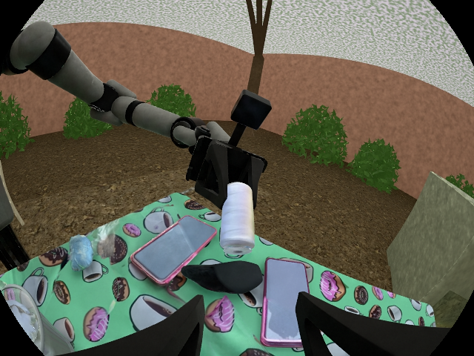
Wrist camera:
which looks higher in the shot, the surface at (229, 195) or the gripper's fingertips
the surface at (229, 195)

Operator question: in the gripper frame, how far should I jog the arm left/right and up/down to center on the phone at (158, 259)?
left: 13.6 centimetres, then down: 8.4 centimetres

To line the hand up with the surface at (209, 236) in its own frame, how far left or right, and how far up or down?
left: 6.1 centimetres, then down: 6.8 centimetres

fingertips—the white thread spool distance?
approximately 8.0 centimetres

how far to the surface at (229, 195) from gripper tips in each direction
left: 1.4 centimetres, then up: 4.2 centimetres, then forward: 8.8 centimetres

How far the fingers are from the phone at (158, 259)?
approximately 23.7 centimetres

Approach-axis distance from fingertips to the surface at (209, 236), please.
approximately 25.4 centimetres

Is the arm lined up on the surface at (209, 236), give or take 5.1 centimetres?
no

